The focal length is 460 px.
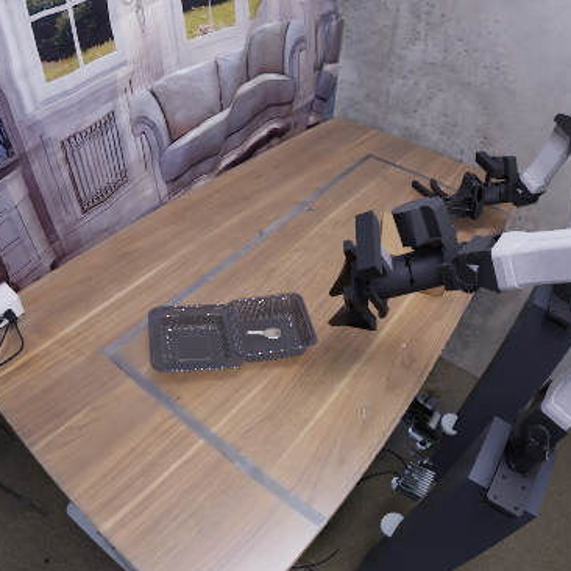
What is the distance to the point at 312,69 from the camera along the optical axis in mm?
1378

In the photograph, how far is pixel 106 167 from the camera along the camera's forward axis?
0.90 metres

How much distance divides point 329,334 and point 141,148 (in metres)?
0.58

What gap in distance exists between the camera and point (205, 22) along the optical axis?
0.91 meters

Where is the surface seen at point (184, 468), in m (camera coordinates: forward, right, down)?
(0.612, -0.140, 0.266)

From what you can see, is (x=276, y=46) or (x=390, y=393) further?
(x=276, y=46)

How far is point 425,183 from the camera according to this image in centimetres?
131.3

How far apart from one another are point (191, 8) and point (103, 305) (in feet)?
2.19

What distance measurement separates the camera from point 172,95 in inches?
37.88

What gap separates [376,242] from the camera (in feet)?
1.89

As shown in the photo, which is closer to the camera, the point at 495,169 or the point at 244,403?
the point at 244,403

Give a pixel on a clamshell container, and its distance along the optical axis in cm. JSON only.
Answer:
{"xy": [189, 328], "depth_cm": 80.5}

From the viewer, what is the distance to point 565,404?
520mm

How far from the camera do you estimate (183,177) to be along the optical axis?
1118 millimetres

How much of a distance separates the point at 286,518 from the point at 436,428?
1.25 metres

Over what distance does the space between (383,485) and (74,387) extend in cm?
119.7

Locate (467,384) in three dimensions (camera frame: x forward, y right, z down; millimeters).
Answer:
(1857, 798, 428)

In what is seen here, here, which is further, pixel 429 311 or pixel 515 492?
pixel 429 311
